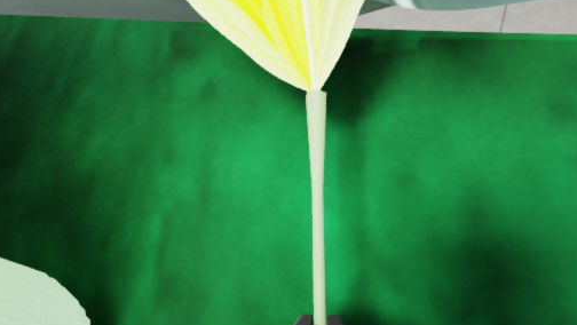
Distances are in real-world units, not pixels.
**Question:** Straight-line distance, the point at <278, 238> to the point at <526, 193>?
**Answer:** Just about 8.0 cm.

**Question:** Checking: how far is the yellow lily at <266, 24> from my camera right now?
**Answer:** 12.9 cm or so.

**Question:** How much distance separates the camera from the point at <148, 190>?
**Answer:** Estimated at 18.1 cm.

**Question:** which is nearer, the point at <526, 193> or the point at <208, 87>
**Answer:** The point at <526, 193> is nearer the lens.

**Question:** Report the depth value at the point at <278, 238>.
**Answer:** Maybe 15.6 cm.

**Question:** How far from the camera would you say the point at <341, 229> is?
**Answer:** The camera is 15.1 cm from the point at <341, 229>.

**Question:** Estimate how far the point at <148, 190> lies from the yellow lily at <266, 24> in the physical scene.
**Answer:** Around 8.6 cm.

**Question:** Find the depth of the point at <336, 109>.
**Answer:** About 16.9 cm.

